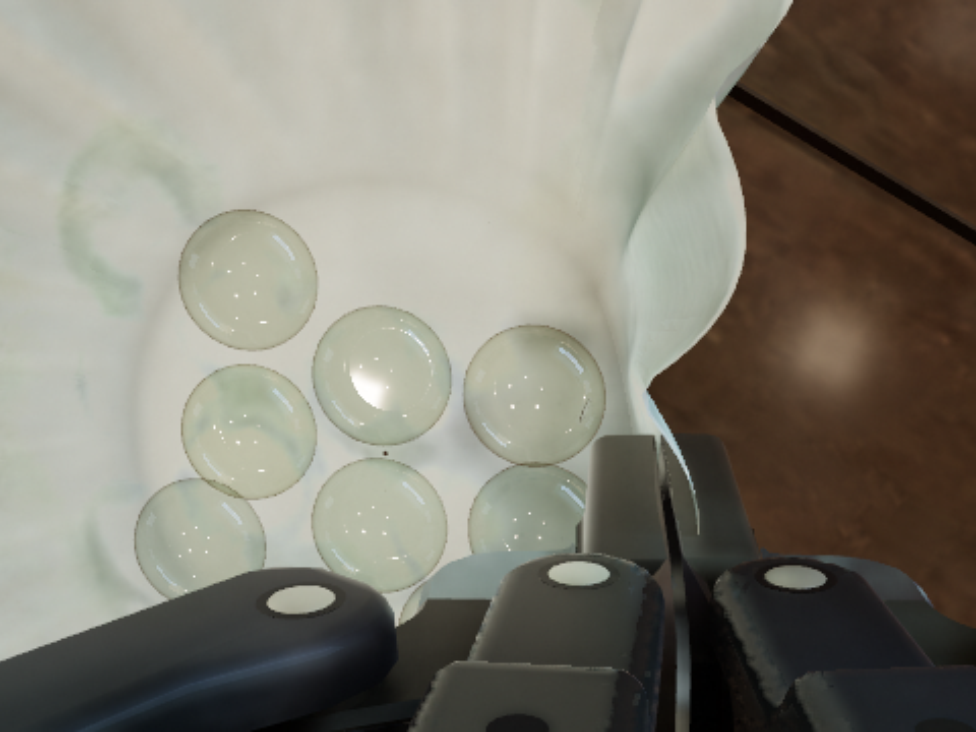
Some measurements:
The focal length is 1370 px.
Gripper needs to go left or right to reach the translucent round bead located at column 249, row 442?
left

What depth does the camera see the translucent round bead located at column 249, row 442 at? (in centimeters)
17 cm

